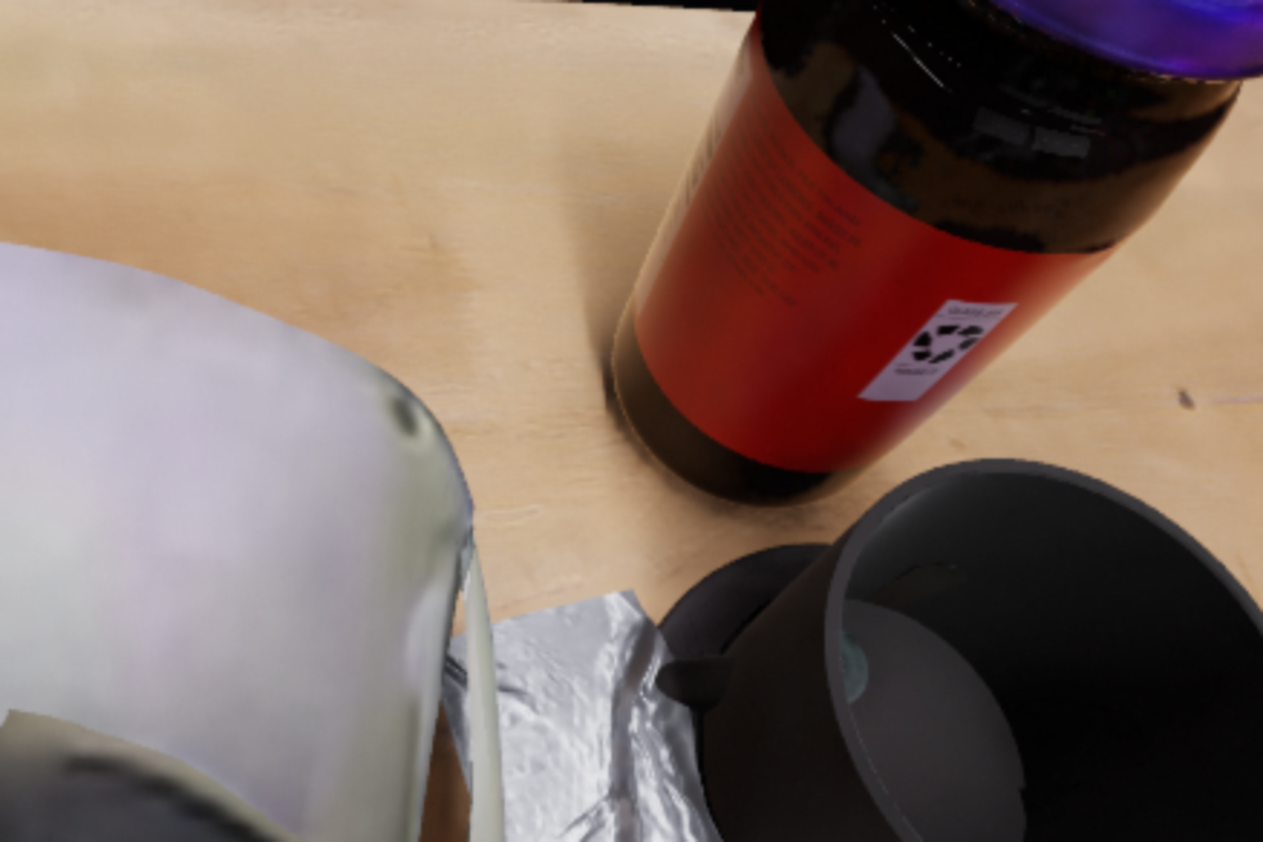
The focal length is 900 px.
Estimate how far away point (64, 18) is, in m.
0.242
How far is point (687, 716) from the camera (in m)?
0.183
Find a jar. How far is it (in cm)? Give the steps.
Position in the image: (751, 309)
Edge pixels: (689, 161), (1040, 317)
Size in pixels = √((1040 − 689)² + (317 − 161)²) = 384 px
Actual size ≈ 6.5 cm
Distance from the camera = focal length × actual size / size in pixels = 900 × 6.5 / 384 = 15.2 cm
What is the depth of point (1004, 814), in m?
0.193
